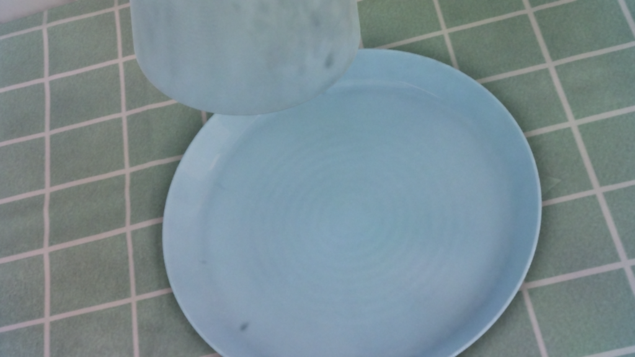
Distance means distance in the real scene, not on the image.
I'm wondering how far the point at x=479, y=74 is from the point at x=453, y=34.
3.1 centimeters
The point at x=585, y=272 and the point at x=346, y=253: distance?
11.1 centimeters
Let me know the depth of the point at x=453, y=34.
48.5 centimeters
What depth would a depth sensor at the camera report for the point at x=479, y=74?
46.8 centimeters
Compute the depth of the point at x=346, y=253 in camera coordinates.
42.9 centimeters
